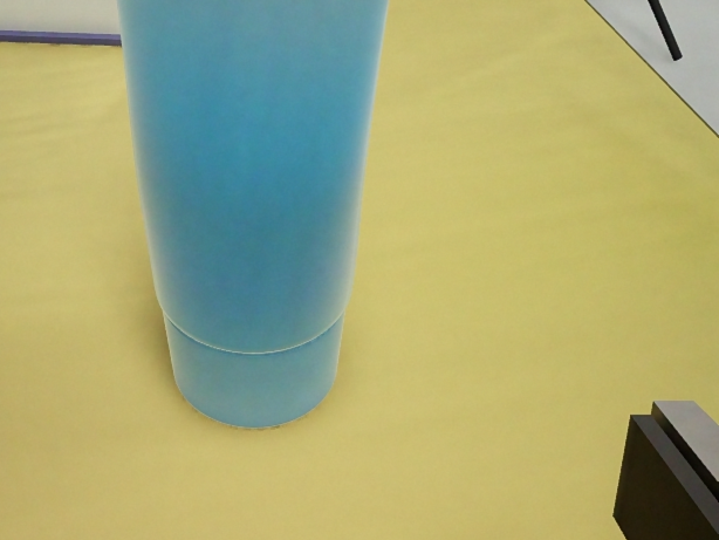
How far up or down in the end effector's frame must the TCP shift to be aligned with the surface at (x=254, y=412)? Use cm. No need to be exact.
Down: 3cm
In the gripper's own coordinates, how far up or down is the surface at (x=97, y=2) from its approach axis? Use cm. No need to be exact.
Up: 3cm
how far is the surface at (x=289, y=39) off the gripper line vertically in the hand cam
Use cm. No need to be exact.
Up: 4cm
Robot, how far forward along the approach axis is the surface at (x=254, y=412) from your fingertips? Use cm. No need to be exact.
6cm
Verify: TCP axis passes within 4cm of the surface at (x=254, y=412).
Yes
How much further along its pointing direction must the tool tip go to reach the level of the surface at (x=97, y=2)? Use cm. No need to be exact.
18cm
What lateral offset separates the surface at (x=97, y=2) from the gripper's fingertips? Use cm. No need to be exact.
Left: 4cm
